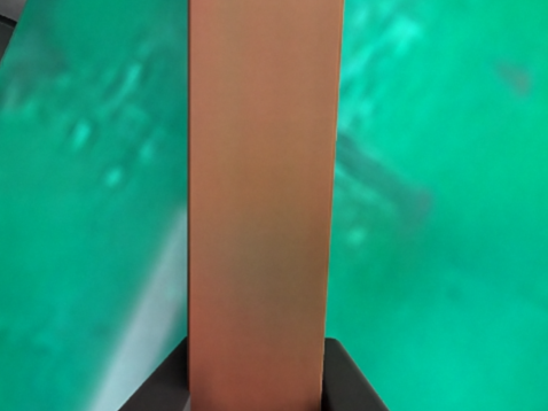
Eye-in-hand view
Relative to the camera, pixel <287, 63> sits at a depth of 7.8 cm.
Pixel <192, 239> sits 8.5 cm from the camera.
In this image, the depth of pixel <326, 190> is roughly 8.3 cm.
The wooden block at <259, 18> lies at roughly 7.7 cm from the camera.
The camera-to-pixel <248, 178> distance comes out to 8.2 cm.
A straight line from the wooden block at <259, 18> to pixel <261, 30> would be 0.1 cm long.
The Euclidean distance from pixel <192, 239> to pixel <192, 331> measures 1.1 cm.
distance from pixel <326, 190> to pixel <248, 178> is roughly 0.8 cm
